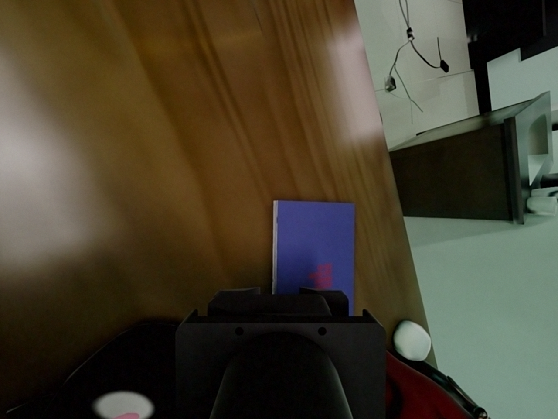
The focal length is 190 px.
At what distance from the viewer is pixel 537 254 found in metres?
0.72

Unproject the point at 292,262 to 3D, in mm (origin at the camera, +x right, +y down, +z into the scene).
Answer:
(18, 67, 245)

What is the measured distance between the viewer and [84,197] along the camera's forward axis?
154 mm

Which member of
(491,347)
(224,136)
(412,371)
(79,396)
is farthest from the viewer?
(491,347)

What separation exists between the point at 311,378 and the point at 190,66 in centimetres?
26.0

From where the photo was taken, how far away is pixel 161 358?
156 millimetres

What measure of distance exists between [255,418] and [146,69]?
250 mm

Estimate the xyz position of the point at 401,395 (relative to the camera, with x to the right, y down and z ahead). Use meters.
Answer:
(0.153, 0.232, 0.239)

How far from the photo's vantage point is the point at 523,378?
0.44 meters

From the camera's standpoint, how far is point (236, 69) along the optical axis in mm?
216

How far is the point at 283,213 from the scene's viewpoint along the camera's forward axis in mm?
237

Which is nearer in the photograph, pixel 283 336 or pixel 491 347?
pixel 283 336

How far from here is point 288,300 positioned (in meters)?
0.11

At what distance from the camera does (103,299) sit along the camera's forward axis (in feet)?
0.53

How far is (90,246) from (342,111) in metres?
0.35

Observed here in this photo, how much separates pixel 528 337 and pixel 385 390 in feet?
2.55

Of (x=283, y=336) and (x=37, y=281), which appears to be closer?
(x=283, y=336)
